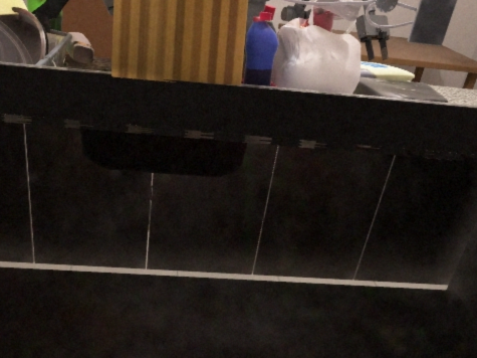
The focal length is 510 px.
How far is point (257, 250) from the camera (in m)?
2.00
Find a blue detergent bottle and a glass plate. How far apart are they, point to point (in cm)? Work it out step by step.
Blue detergent bottle: at (258, 46), depth ≈ 110.4 cm
Glass plate: at (23, 53), depth ≈ 106.9 cm
Offset across the image ≈ 49.7 cm
Depth offset = 110.4 − 106.9 = 3.5 cm
Total distance = √(offset across the image² + depth offset²) = √(49.7² + 3.5²) = 49.8 cm
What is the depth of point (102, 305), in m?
1.78
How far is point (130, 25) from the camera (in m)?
1.06
